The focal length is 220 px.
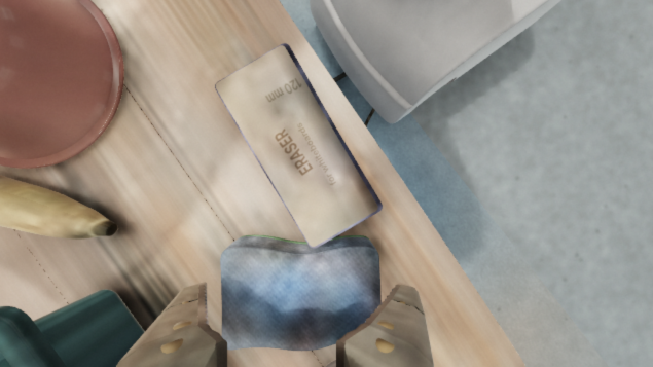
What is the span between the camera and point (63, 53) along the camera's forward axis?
15.4 cm

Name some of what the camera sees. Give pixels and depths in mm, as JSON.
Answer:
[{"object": "beige eraser block", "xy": [265, 107], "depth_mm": 142}, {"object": "yellow banana", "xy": [28, 205], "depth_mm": 158}]

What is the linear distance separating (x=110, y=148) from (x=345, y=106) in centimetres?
20.2

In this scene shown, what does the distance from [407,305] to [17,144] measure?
0.29m

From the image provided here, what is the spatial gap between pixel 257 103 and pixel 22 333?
180mm

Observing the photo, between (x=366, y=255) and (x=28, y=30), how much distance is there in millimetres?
263

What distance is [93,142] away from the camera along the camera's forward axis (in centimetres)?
18.3

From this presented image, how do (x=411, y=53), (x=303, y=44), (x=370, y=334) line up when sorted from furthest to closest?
1. (x=411, y=53)
2. (x=303, y=44)
3. (x=370, y=334)

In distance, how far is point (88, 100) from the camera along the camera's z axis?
0.17 meters

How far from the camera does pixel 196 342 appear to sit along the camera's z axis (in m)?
0.08

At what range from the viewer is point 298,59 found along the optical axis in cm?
18.4

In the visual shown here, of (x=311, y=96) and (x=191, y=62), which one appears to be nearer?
(x=311, y=96)

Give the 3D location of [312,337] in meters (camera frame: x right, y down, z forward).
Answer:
(-0.010, 0.109, 0.155)

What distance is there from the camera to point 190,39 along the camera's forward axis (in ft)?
0.60

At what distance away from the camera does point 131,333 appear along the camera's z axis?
173 millimetres

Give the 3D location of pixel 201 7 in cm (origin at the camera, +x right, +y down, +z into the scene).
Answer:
(-10.5, -14.7, 18.3)

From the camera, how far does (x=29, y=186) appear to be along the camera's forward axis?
17.0 centimetres

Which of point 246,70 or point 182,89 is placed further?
point 182,89
